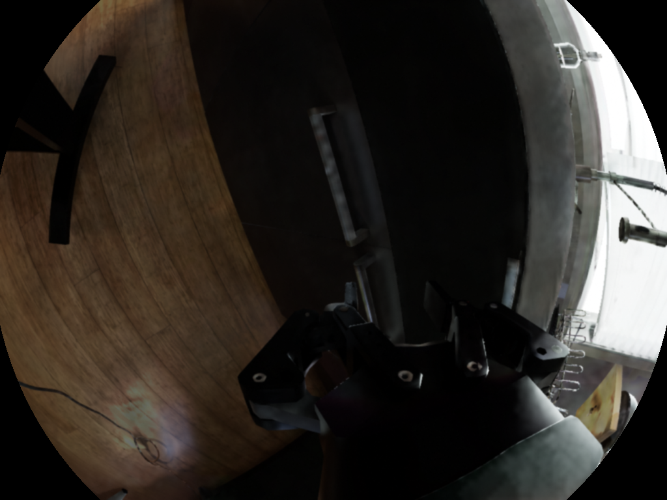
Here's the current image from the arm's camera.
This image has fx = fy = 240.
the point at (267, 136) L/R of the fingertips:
left
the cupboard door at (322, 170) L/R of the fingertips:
left
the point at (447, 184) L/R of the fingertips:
right
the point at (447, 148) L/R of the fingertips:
right
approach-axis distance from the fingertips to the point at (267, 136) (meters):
0.256
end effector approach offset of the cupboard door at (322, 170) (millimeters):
175
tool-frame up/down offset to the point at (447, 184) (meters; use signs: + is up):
0.081
